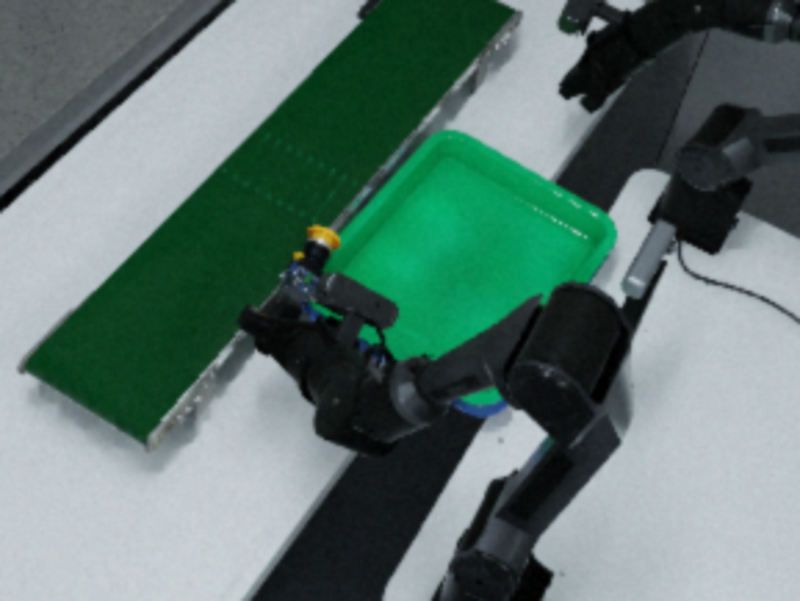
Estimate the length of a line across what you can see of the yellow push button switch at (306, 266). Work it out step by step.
Actual size: about 8.1 cm
Edge pixels: (290, 296), (328, 230)
Apparent size = sqrt((328 - 290)^2 + (296 - 230)^2) = 76 px
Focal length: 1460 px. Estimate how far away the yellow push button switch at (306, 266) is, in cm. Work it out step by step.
Depth = focal length * actual size / apparent size = 1460 * 8.1 / 76 = 155.6 cm
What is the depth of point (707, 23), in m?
1.546
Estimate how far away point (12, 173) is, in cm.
155.5
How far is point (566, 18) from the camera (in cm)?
159.5
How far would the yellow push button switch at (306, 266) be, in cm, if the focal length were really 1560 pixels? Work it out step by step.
Depth = focal length * actual size / apparent size = 1560 * 8.1 / 76 = 166.3 cm
